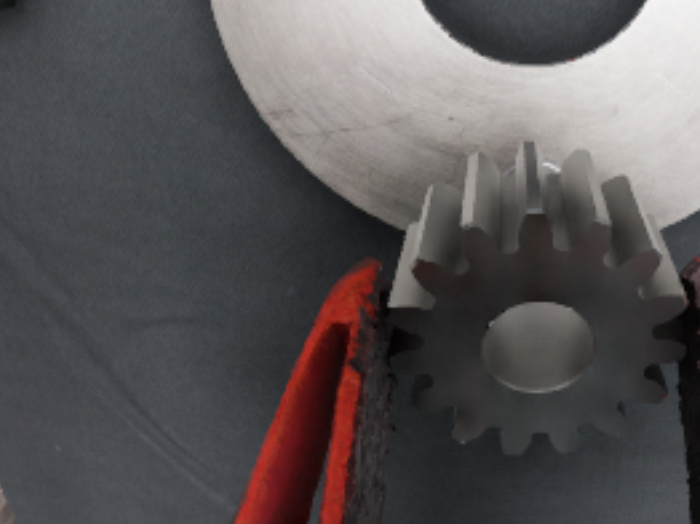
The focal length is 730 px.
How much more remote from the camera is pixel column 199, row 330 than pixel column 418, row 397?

That's about 0.094 meters.

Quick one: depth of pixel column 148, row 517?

Pixel column 148, row 517 sits about 0.248 meters away.

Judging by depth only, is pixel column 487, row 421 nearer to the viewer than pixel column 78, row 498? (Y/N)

Y

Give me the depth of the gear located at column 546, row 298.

Estimated at 0.093 meters.

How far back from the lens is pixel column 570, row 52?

Approximately 0.142 meters.

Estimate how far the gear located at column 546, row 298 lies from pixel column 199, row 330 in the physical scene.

About 0.126 meters.

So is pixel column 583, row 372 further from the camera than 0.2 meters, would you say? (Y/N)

N

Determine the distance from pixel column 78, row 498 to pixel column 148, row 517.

Around 0.028 meters.

